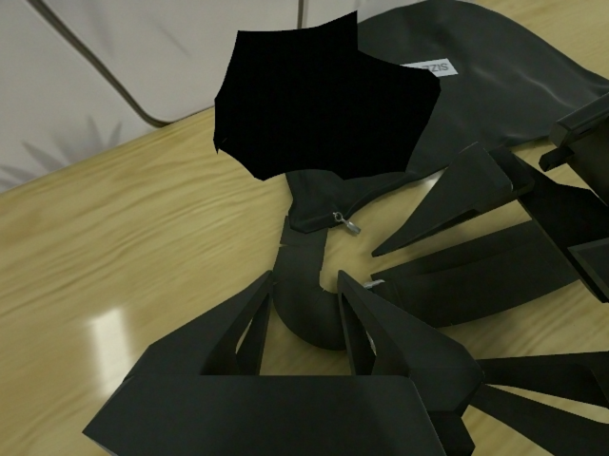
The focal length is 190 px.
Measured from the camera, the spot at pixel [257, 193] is 18 cm away.
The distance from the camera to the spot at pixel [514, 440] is 12 cm.
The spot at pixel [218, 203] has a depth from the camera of 17 cm.
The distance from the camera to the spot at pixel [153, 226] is 17 cm.
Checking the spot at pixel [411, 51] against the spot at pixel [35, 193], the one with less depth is the spot at pixel [35, 193].
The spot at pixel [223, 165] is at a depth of 19 cm.
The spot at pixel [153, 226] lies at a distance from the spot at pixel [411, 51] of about 34 cm.
